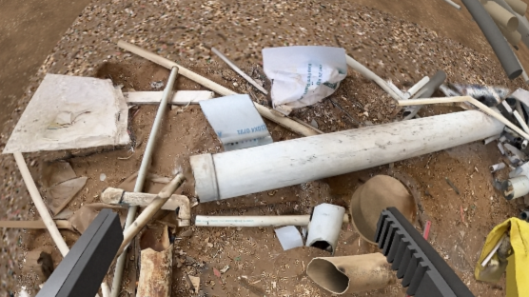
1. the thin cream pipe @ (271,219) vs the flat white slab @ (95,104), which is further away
the flat white slab
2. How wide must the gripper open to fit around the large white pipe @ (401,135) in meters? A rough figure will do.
0.11 m
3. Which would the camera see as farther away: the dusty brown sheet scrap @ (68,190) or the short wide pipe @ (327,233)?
the dusty brown sheet scrap
